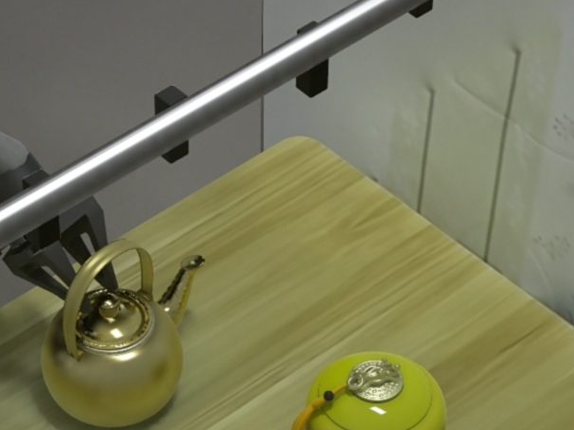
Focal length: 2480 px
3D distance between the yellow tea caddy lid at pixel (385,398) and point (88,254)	0.3 m
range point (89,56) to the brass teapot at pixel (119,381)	1.6 m
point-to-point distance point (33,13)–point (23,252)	1.7 m
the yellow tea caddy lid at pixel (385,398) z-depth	2.2 m
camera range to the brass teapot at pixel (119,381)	2.2 m
